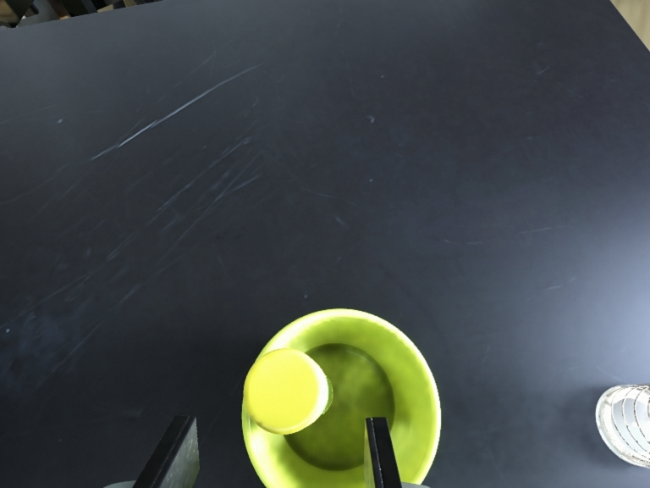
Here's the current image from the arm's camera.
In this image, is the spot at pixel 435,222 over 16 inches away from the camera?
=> No
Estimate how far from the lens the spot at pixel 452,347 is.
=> The range from the camera to the spot at pixel 452,347 is 10.6 inches.
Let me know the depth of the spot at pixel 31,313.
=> In camera coordinates, the spot at pixel 31,313 has a depth of 10.9 inches.
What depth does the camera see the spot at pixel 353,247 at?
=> In this image, the depth of the spot at pixel 353,247 is roughly 11.7 inches.
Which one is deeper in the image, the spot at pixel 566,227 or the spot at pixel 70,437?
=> Of the spot at pixel 70,437 and the spot at pixel 566,227, the one with the larger depth is the spot at pixel 566,227.
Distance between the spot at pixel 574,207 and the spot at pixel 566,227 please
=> The actual distance between the spot at pixel 574,207 and the spot at pixel 566,227 is close to 0.8 inches.
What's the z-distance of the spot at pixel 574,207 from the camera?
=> The spot at pixel 574,207 is at a depth of 12.2 inches.
